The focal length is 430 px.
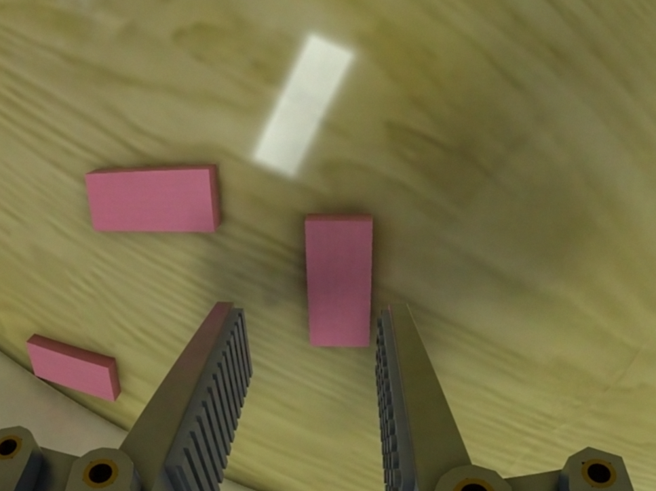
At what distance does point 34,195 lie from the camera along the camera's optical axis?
0.448 feet

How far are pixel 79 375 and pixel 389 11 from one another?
18.3cm

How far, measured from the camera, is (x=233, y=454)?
0.18 metres

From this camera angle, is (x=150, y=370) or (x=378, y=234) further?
(x=150, y=370)

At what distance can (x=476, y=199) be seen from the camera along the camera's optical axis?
128mm

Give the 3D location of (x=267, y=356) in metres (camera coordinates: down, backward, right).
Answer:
(0.042, -0.156, -0.023)

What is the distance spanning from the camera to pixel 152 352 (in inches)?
6.27

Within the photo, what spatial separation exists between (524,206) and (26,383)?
0.745ft

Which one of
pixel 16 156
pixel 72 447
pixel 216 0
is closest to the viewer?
pixel 216 0

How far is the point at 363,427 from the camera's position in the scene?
168 millimetres

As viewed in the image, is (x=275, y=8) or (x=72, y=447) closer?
(x=275, y=8)

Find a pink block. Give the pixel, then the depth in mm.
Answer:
[340,266], 131 mm

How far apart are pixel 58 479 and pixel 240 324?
0.06m

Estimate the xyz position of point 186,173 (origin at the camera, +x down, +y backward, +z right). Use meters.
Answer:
(-0.021, -0.123, -0.043)

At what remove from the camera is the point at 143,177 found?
12.4cm

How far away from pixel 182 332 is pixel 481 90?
0.13 m

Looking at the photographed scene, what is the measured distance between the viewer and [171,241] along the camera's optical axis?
0.14 metres

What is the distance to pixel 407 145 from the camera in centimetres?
12.4
